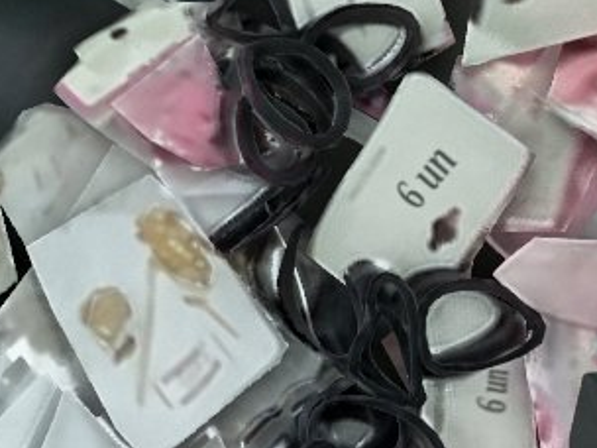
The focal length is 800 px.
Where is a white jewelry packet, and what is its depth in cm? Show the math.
Position in the image: (167, 370)
Endpoints: (80, 361), (223, 257)
Apparent size = sqrt((223 - 80)**2 + (361 - 257)**2) = 177 px
Real size ~ 5.6 cm
Depth = focal length * real size / apparent size = 800 * 5.6 / 177 = 25.3 cm
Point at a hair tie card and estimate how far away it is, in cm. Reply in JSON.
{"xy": [431, 201], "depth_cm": 23.3}
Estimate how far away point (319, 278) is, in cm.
25.6
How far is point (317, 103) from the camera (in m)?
0.257
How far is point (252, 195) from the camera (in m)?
0.259
